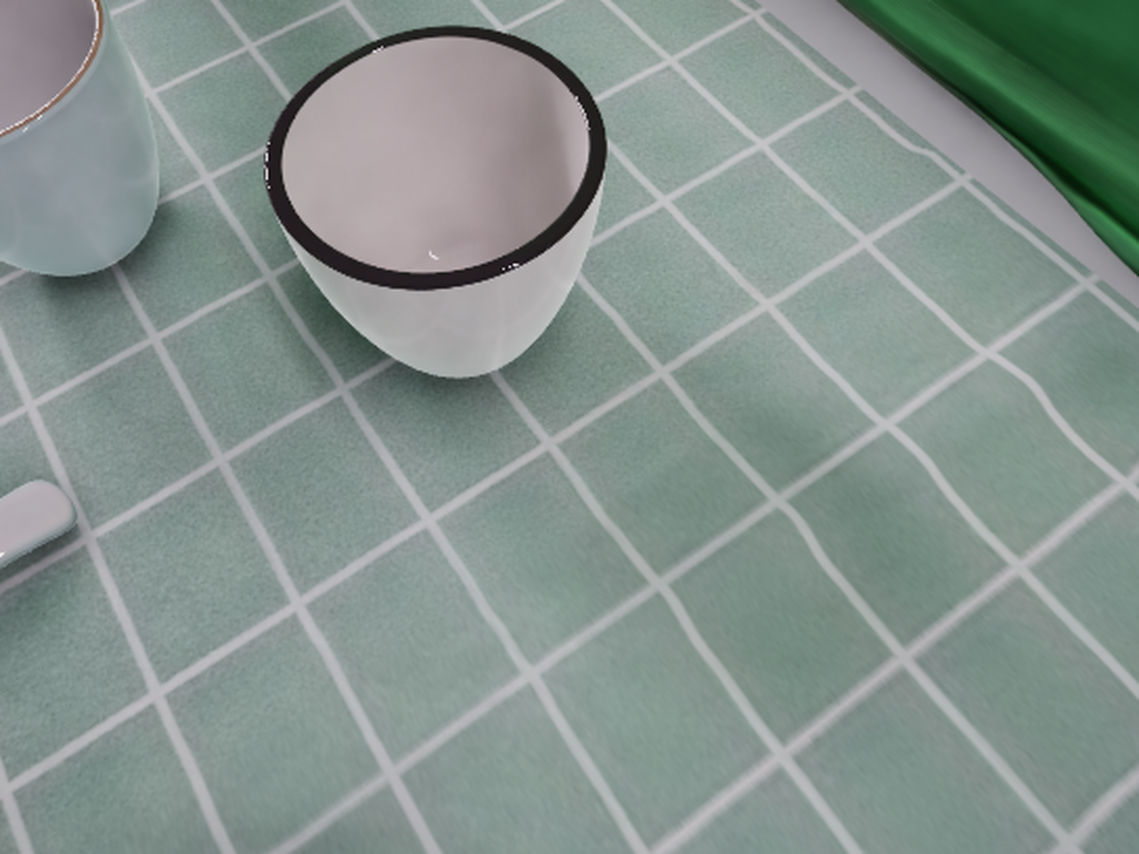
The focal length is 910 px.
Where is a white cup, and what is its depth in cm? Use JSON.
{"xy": [432, 149], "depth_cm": 24.9}
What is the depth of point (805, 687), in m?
0.215
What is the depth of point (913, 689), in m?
0.214
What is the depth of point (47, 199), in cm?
23.1
